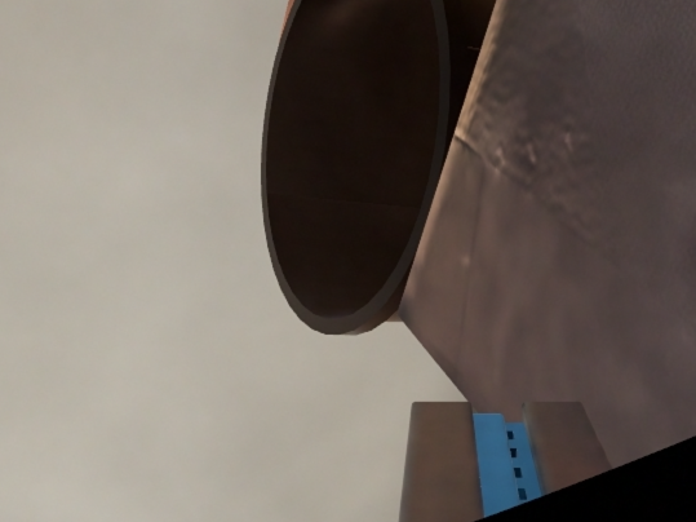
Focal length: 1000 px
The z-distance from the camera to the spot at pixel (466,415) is nine centimetres.
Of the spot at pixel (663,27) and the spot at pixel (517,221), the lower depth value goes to the spot at pixel (663,27).
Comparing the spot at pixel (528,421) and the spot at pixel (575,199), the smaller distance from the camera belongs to the spot at pixel (528,421).
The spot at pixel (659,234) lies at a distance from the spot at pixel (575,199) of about three centimetres.
